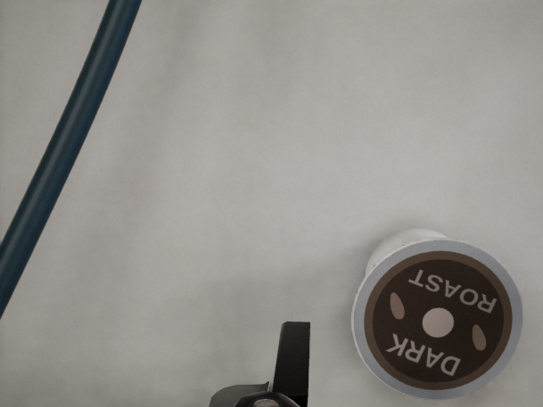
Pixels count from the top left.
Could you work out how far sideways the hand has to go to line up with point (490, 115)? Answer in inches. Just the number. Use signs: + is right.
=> 1
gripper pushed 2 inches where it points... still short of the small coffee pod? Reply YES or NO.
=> NO
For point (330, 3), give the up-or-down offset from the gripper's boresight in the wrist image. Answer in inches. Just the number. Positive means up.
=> 3
